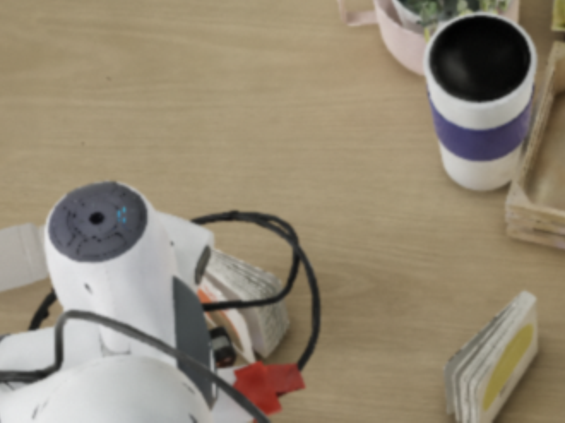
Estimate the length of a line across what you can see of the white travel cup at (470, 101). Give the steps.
Physical size ≈ 8.1 cm
Edges: (430, 101), (532, 101)
Apparent size = 532 − 430 = 102 px
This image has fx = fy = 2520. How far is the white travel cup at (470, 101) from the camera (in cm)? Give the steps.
Depth = focal length × physical size ÷ apparent size = 2520 × 8.1 ÷ 102 = 200.1 cm
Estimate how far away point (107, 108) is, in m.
2.227
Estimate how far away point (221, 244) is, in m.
2.141
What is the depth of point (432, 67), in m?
2.003
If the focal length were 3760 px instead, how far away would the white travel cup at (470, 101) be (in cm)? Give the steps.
Depth = focal length × physical size ÷ apparent size = 3760 × 8.1 ÷ 102 = 298.6 cm
